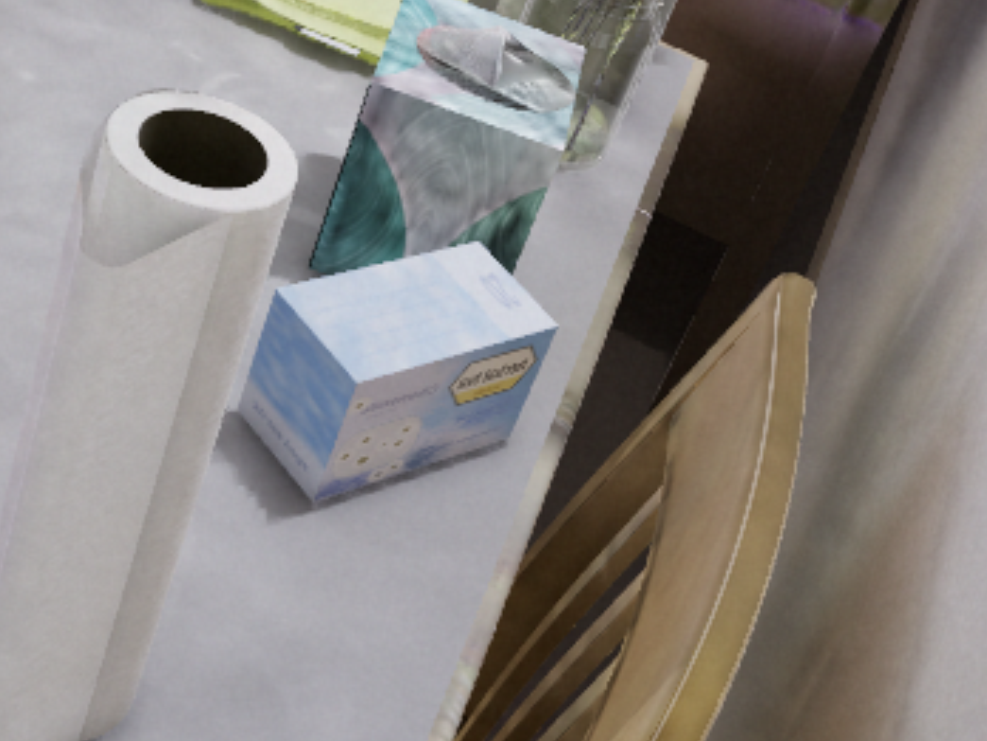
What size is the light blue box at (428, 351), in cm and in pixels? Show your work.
Physical span ≈ 15.8 cm
Opposite edges: (241, 413), (547, 312)
Span in the image = √((547 - 241)² + (413 - 312)²) = 322 px
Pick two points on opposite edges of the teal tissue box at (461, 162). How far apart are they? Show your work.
Physical span ≈ 10.5 cm
Opposite edges: (354, 123), (544, 193)
Span in the image = √((544 - 354)² + (193 - 123)²) = 202 px
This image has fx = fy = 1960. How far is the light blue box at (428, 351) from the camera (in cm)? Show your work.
Distance from the camera = focal length × physical span / span in the image = 1960 × 15.8 / 322 = 96.2 cm
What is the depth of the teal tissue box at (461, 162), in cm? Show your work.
Distance from the camera = focal length × physical span / span in the image = 1960 × 10.5 / 202 = 101.9 cm
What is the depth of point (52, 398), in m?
0.627
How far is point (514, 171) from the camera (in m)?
1.032
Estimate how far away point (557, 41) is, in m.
1.106
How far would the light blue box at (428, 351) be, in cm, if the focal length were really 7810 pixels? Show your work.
Distance from the camera = focal length × physical span / span in the image = 7810 × 15.8 / 322 = 383.2 cm
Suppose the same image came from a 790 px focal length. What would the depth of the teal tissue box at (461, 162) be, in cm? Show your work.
Distance from the camera = focal length × physical span / span in the image = 790 × 10.5 / 202 = 41.1 cm
